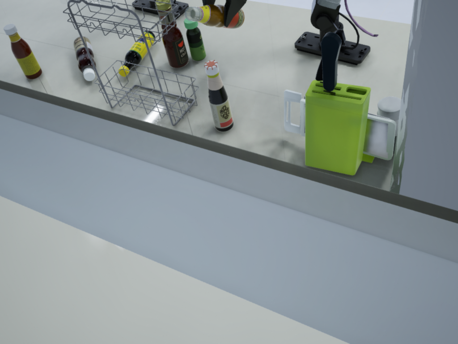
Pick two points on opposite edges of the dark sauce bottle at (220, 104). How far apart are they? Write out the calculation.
True size ≈ 4.6 cm
Endpoints: (210, 107), (229, 103)
Apparent size = √((229 − 210)² + (107 − 103)²) = 19 px
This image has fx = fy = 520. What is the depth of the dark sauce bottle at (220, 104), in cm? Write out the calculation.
Distance from the camera = focal length × true size / apparent size = 520 × 4.6 / 19 = 125.9 cm
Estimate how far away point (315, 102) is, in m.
1.009
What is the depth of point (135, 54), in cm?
149.9
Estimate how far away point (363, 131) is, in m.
1.060
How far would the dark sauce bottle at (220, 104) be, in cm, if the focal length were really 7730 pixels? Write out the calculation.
Distance from the camera = focal length × true size / apparent size = 7730 × 4.6 / 19 = 1871.5 cm
